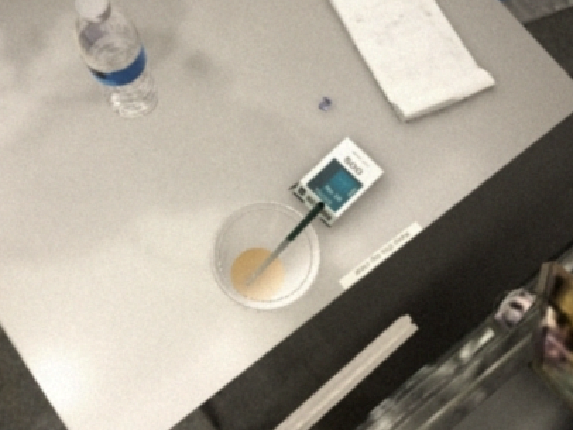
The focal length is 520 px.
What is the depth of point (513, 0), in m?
0.78
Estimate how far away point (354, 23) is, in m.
0.69
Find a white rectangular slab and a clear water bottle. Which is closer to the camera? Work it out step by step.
White rectangular slab: at (402, 50), depth ≈ 68.7 cm
Clear water bottle: at (124, 93), depth ≈ 57.2 cm
Comparison: 57.2 < 68.7
Closer: clear water bottle
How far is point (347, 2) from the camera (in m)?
0.70
